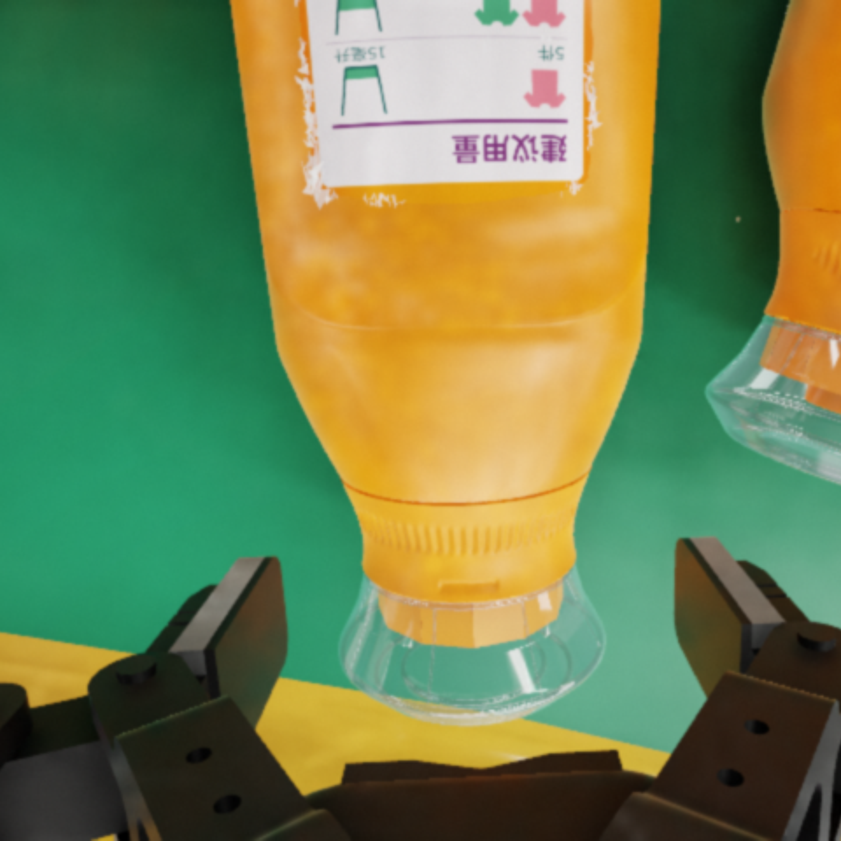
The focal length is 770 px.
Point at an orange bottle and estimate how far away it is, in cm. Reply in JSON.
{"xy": [501, 132], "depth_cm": 13.5}
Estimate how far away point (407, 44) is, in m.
0.131
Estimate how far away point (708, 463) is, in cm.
21.4
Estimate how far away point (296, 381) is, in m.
0.149
